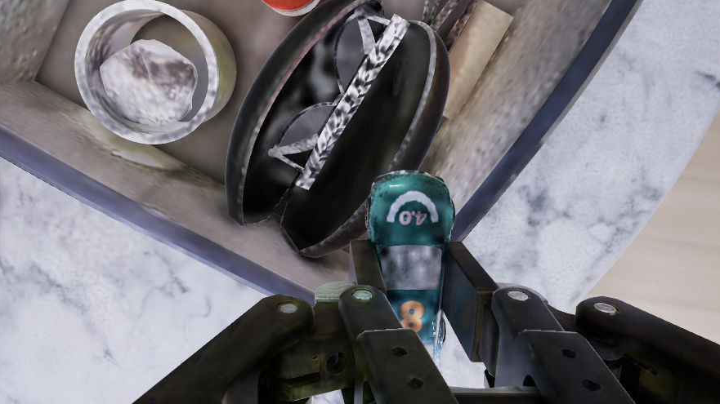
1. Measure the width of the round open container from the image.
9.5 cm
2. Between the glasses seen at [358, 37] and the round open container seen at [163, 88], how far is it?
12.5 cm
